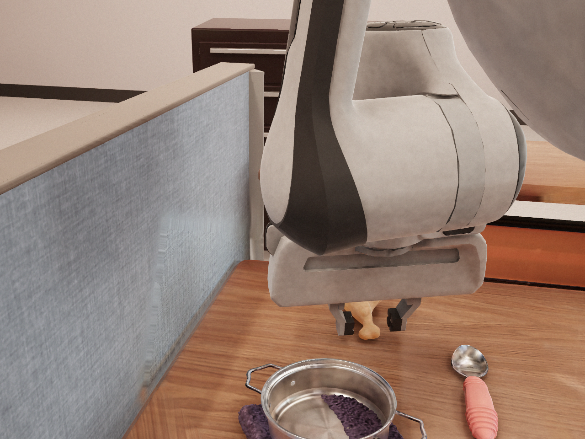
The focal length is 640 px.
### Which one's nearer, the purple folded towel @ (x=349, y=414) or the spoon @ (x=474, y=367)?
The purple folded towel.

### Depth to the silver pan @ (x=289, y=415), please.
49.6 centimeters.

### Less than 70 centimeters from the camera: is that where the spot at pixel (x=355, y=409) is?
Yes.

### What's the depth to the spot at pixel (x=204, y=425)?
50.9 centimeters.

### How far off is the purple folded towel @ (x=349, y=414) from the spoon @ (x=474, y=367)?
15.3 centimeters.

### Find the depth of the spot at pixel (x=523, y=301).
71.0 centimeters.

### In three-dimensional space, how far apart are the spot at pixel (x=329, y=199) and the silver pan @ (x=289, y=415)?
20.5 centimeters.

